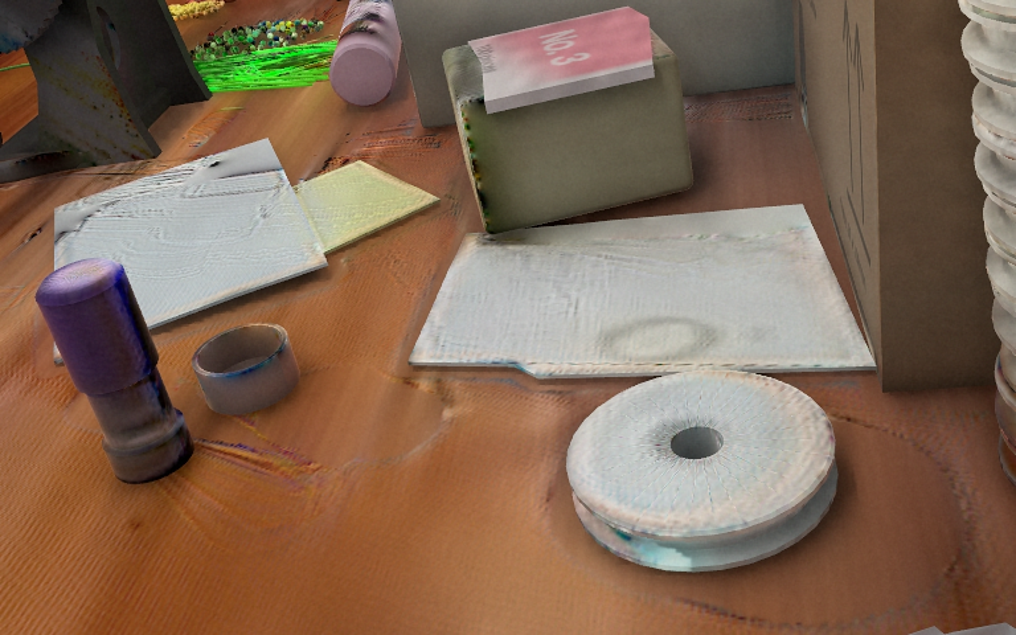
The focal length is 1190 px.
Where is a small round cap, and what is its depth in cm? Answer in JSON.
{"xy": [262, 349], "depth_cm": 33.9}
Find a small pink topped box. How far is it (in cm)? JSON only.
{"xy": [588, 105], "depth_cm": 36.2}
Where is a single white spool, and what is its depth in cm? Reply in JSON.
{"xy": [679, 454], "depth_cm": 26.1}
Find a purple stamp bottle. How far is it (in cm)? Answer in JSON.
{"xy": [132, 412], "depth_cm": 29.3}
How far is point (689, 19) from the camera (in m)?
0.437
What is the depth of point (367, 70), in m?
0.504
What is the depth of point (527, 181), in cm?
37.1
